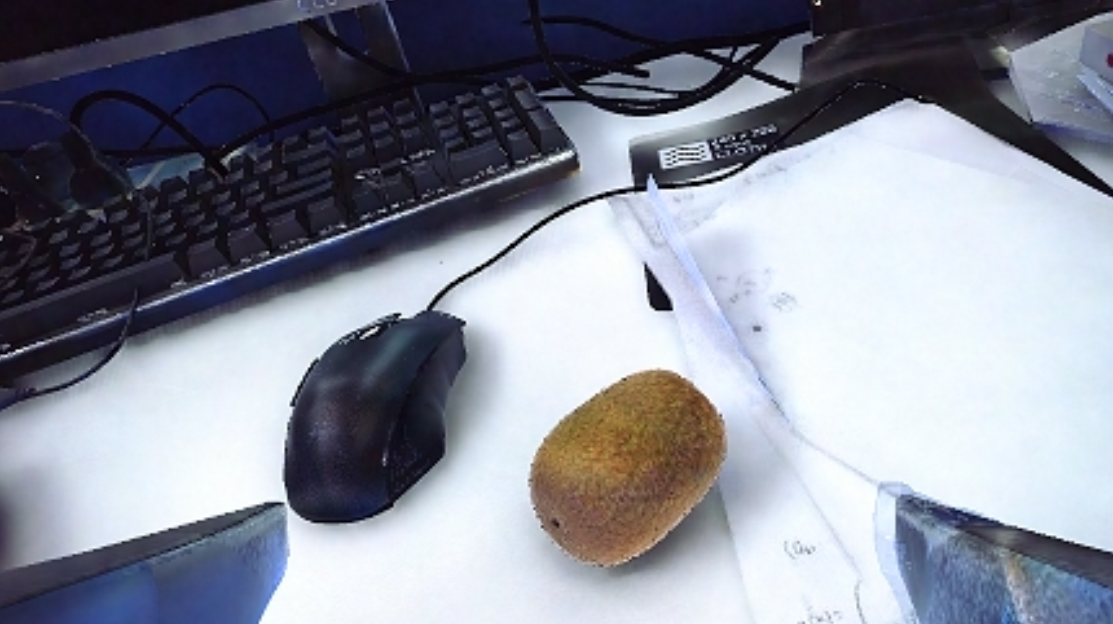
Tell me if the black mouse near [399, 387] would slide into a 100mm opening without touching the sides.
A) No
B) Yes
B
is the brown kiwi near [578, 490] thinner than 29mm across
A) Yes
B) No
B
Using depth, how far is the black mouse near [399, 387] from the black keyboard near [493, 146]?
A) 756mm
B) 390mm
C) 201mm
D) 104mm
C
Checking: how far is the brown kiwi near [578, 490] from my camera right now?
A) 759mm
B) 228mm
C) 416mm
B
